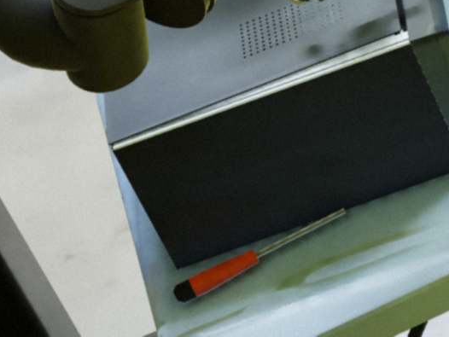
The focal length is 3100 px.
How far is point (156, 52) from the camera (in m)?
3.158
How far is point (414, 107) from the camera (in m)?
3.069
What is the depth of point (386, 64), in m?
3.035
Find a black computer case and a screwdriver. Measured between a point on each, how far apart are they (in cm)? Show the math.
Black computer case: at (417, 93), depth ≈ 305.9 cm
Screwdriver: at (201, 282), depth ≈ 310.1 cm
Offset in the image plane ≈ 28.7 cm
Depth offset = 310.1 - 305.9 = 4.2 cm
Distance = √(offset in the image plane² + depth offset²) = √(28.7² + 4.2²) = 29.0 cm
